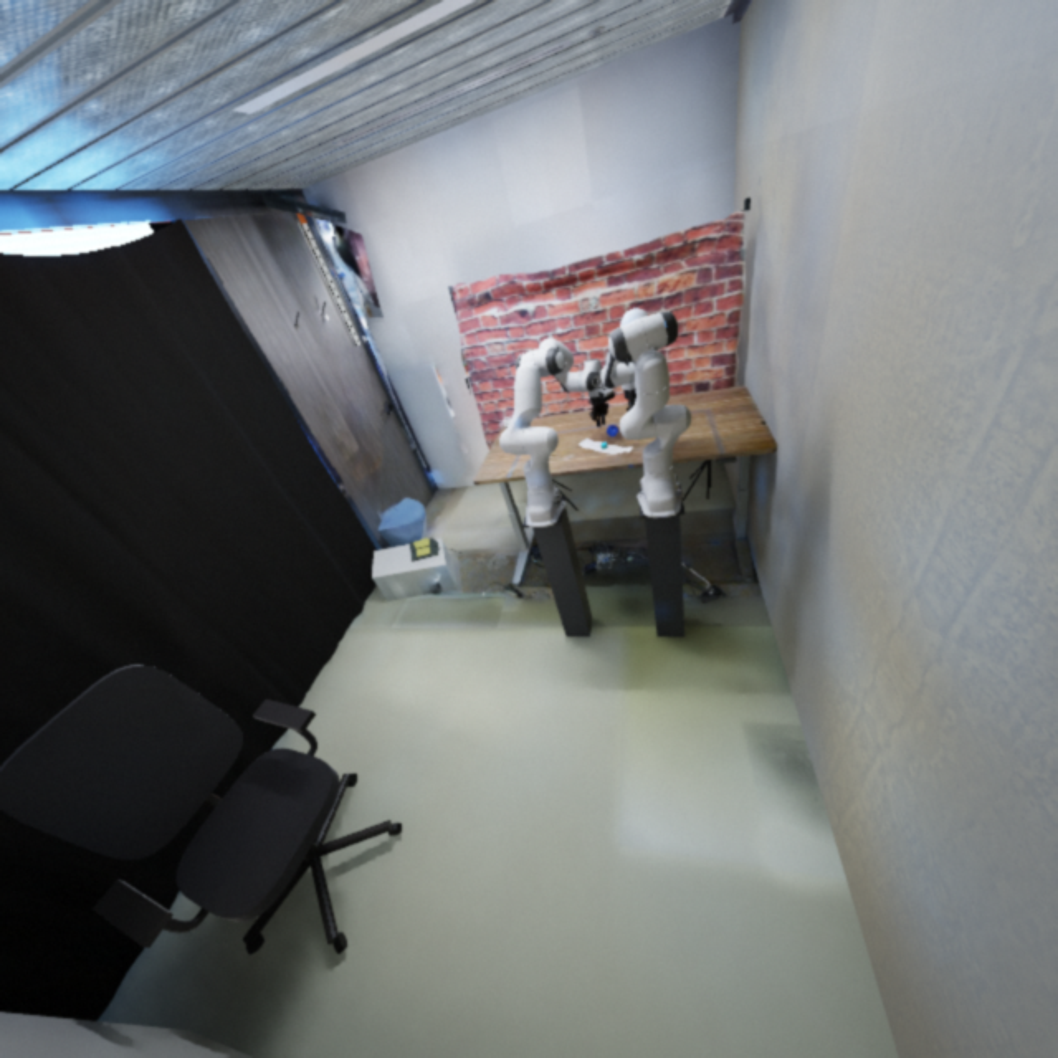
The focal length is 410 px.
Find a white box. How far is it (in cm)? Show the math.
Location: (409, 561)
Opposite edges: (372, 576), (452, 562)
Size in the image = √((452 - 372)² + (576 - 562)²) = 81 px
Physical size ≈ 56.1 cm
Distance = focal length × physical size / size in the image = 410 × 56.1 / 81 = 284.0 cm
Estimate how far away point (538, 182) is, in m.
2.543
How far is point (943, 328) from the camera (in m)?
0.756
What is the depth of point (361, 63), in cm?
135.6
